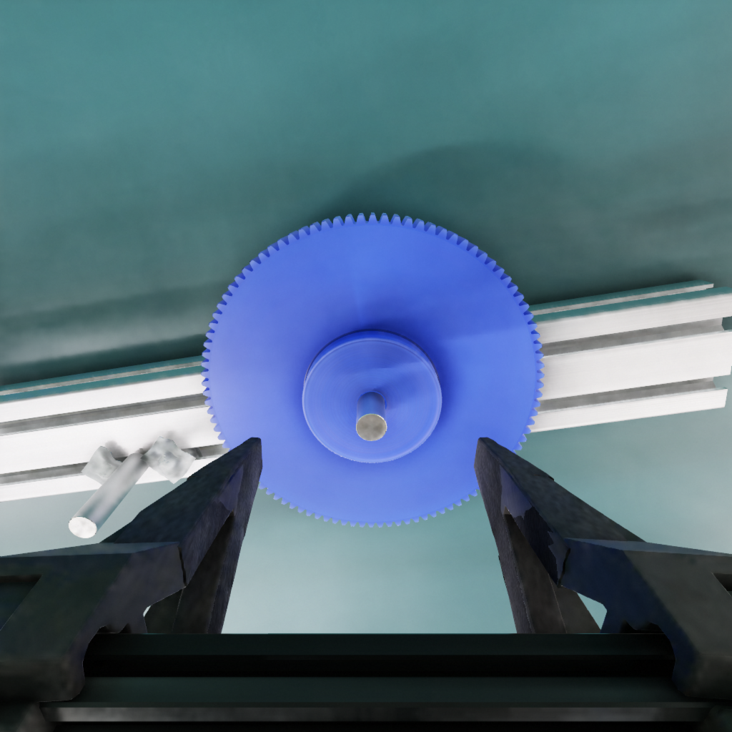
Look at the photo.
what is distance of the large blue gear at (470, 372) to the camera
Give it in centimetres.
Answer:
18.7 cm, roughly.
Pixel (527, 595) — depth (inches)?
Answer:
Estimated at 4.3 in.
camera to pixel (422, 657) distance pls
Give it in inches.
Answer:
The camera is 2.6 in from pixel (422, 657).
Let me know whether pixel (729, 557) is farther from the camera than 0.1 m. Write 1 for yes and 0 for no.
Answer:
0
